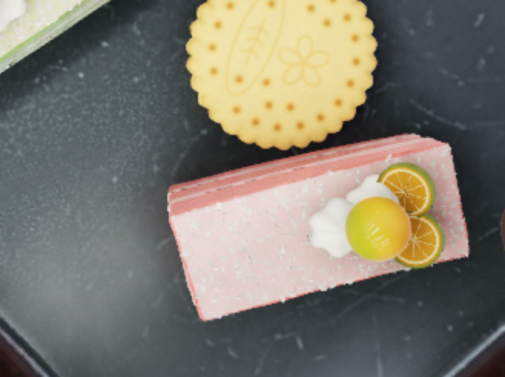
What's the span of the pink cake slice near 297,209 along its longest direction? around 2.6 inches
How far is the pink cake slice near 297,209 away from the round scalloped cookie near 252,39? around 1.8 inches
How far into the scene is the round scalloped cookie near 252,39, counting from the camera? around 8.4 inches
